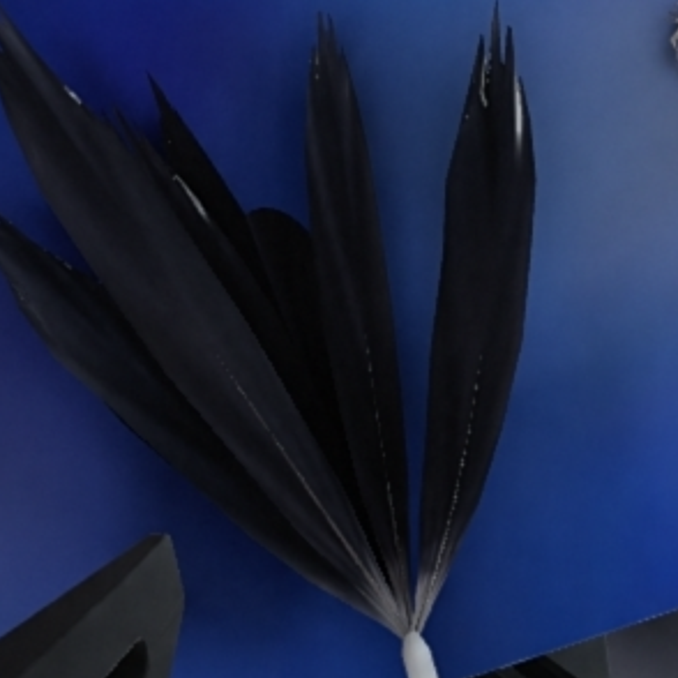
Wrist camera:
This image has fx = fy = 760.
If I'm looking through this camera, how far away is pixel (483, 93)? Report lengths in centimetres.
15.4
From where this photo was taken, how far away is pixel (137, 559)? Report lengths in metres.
0.105
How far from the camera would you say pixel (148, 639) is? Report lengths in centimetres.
10.7
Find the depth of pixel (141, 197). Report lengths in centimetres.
15.2
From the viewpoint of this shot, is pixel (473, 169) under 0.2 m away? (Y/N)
Y
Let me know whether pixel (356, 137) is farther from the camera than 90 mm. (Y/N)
Y
